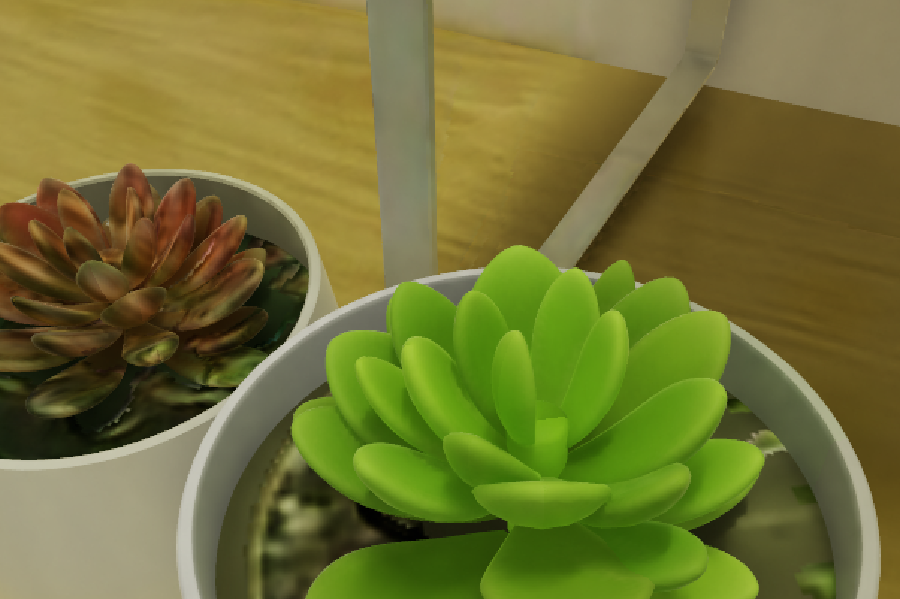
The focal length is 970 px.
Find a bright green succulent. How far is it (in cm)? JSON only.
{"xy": [615, 525], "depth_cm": 10.9}
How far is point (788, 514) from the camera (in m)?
0.138
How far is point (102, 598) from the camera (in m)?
0.187
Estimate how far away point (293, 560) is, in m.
0.139
